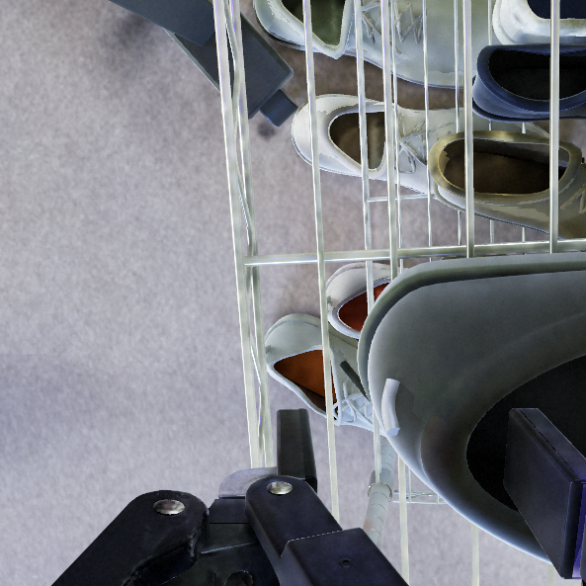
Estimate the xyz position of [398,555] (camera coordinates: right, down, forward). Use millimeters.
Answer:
(148, 368, 932)

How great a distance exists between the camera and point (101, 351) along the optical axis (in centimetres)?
97.3

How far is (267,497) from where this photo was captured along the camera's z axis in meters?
0.115

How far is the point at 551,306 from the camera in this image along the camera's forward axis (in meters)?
0.194

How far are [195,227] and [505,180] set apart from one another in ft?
1.415

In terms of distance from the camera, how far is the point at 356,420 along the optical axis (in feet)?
2.664

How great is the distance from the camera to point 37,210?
951mm

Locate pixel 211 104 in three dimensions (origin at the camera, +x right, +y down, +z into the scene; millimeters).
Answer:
(-105, -245, 867)

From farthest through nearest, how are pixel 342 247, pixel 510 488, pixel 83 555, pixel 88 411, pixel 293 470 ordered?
pixel 88 411
pixel 342 247
pixel 510 488
pixel 293 470
pixel 83 555

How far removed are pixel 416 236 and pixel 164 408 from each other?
1.431 ft

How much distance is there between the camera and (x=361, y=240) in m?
0.858

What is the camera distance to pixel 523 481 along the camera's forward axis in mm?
151

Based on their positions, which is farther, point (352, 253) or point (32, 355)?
point (32, 355)

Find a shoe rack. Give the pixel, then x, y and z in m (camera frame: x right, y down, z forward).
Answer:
[234, 28], at (-0.025, -0.112, 0.284)

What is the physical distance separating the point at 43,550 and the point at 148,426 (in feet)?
0.990

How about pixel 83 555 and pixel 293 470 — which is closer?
pixel 83 555

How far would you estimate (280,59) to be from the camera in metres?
0.776

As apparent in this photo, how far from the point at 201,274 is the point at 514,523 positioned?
77.1cm
